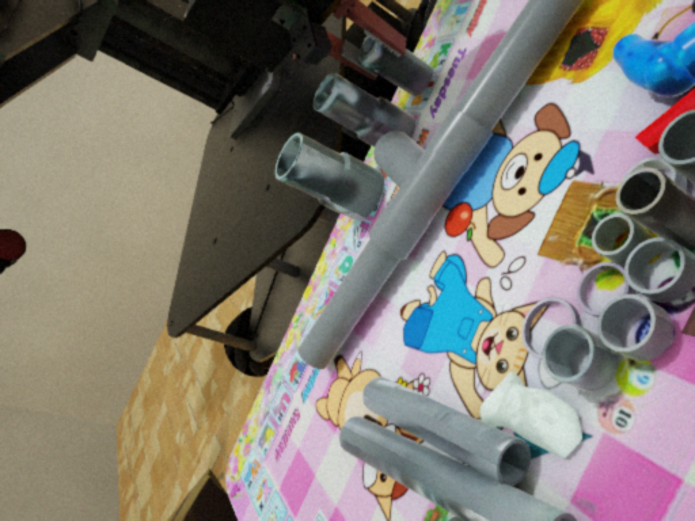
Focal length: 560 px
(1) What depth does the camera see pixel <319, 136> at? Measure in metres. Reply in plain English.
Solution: Its depth is about 0.767 m.
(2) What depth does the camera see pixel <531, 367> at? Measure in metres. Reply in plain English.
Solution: Its depth is about 0.334 m.
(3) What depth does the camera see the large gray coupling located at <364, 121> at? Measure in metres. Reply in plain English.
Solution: Its depth is about 0.514 m.
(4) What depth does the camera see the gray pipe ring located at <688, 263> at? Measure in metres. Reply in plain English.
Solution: Its depth is about 0.267 m.
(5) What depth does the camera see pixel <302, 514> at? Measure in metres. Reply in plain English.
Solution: Its depth is about 0.471 m.
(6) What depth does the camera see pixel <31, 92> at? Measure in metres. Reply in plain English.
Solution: Its depth is about 1.784 m.
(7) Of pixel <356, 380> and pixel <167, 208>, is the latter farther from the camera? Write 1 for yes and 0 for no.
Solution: 1
